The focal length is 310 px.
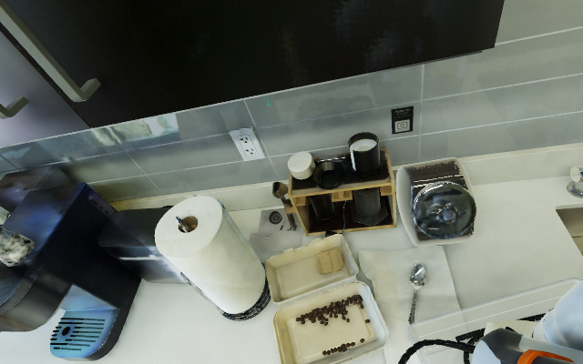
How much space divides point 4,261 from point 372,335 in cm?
80.6

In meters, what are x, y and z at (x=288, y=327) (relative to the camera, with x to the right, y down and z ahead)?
(-0.008, 0.352, 0.762)

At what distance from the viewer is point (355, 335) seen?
70.9 centimetres

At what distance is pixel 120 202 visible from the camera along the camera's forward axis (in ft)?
3.557

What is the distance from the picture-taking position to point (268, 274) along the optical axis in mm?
828

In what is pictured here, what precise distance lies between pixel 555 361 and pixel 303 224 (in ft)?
2.148

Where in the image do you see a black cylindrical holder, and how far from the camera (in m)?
(363, 163), 0.721 m

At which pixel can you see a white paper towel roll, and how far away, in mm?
[231,273], 666 mm

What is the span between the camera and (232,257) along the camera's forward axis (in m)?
0.653

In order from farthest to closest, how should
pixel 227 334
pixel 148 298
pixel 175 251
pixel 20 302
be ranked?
pixel 148 298
pixel 227 334
pixel 20 302
pixel 175 251

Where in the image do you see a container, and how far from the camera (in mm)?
(315, 290), 758 mm

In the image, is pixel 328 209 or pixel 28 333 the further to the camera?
pixel 28 333

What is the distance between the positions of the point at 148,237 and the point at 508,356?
2.425 feet

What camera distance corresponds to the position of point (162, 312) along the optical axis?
0.878 metres

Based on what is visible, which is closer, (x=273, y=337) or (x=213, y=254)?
(x=213, y=254)

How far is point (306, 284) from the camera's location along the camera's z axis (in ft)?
2.666

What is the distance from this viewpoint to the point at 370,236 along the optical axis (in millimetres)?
866

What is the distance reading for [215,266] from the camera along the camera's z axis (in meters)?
0.626

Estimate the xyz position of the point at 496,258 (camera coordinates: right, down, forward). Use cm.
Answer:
(48.3, 18.1, 74.0)

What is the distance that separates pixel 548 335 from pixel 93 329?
0.997m
